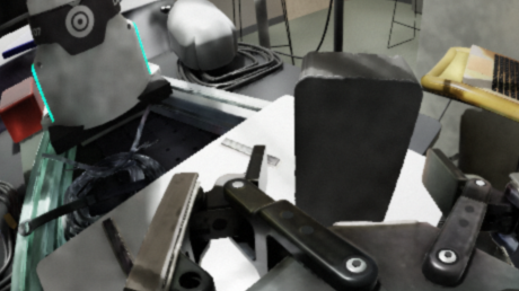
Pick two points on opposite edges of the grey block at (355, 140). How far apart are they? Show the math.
Real span ≈ 5.1 cm
Edge pixels: (294, 138), (409, 142)
Span in the image = √((409 − 294)² + (142 − 138)²) = 115 px
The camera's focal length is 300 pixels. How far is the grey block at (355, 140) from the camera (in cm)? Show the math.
Depth = focal length × real span ÷ span in the image = 300 × 5.1 ÷ 115 = 13.3 cm
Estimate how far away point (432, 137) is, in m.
0.36
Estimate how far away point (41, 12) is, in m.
0.22
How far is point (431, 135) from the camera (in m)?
0.36
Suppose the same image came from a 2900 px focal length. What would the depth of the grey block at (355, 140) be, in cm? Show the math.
Depth = focal length × real span ÷ span in the image = 2900 × 5.1 ÷ 115 = 128.6 cm
